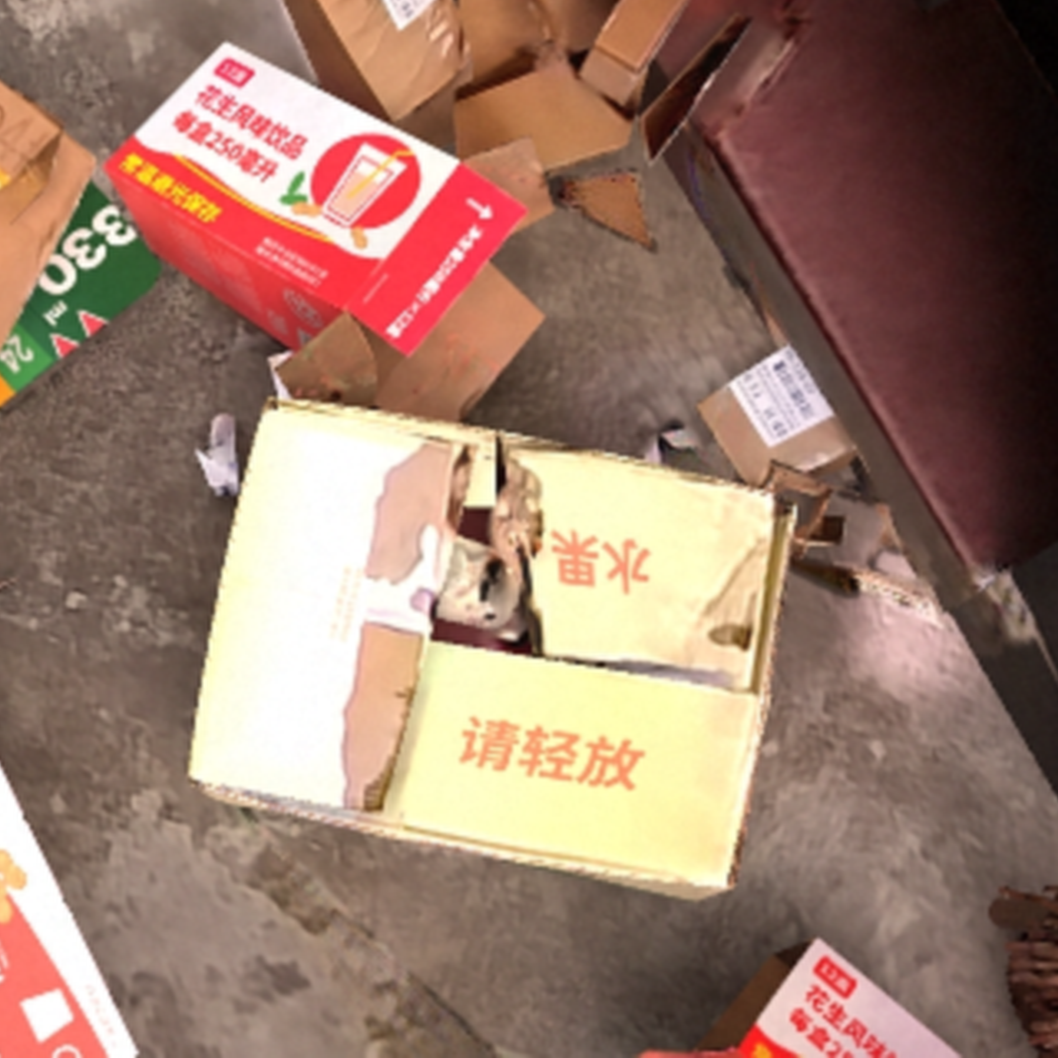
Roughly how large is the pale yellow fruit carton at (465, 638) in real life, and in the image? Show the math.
True size: about 47.5 cm
Opposite edges: (222, 586), (770, 703)
Size in the image = sqrt((770 - 222)^2 + (703 - 586)^2) = 560 px
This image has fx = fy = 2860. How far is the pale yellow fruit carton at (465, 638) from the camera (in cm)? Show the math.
Depth = focal length * true size / size in the image = 2860 * 47.5 / 560 = 242.6 cm
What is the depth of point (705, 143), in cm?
273.8
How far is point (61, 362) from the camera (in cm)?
280.5
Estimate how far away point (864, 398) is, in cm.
267.2
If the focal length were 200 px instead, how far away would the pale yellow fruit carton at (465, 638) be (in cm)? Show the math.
Depth = focal length * true size / size in the image = 200 * 47.5 / 560 = 17.0 cm
